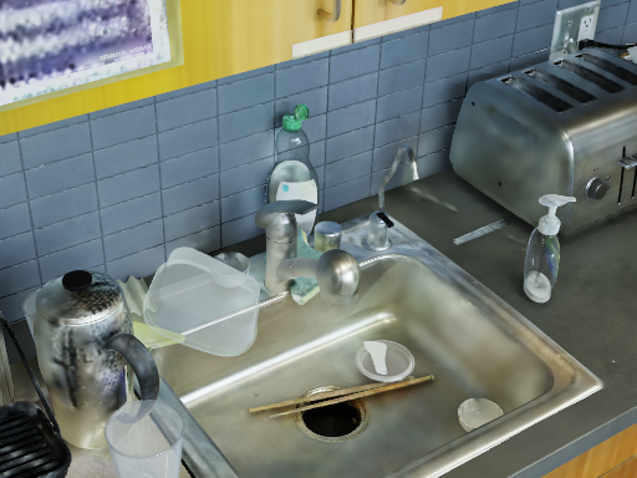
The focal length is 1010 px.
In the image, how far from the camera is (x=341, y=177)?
168.9 centimetres

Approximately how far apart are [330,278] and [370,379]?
0.353 meters

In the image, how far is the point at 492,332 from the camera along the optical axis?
1492 millimetres

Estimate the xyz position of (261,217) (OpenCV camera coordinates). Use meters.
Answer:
(-0.080, -0.031, 1.435)

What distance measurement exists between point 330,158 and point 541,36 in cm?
46.6

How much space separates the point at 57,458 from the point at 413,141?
0.876 m

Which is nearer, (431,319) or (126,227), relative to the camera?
(126,227)

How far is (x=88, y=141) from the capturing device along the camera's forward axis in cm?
137.4

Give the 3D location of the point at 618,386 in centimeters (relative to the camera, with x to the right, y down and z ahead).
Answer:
(41.0, 20.1, 138.3)

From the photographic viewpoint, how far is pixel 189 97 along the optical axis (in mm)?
1433

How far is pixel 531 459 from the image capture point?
49.97 inches

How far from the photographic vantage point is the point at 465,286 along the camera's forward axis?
154.8cm

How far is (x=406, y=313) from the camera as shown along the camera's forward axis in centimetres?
166.5

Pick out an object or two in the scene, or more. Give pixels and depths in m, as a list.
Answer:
- silver coffee carafe (106, 370): 1.175 m
- thin grey strip (503, 224): 1.692 m
- sink faucet (331, 278): 1.266 m
- clear dish soap bottle (288, 178): 1.549 m

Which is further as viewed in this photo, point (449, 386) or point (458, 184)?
point (458, 184)

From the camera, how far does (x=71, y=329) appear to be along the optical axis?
1136 millimetres

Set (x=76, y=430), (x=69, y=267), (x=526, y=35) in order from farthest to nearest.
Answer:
(x=526, y=35)
(x=69, y=267)
(x=76, y=430)

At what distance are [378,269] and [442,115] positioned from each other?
317mm
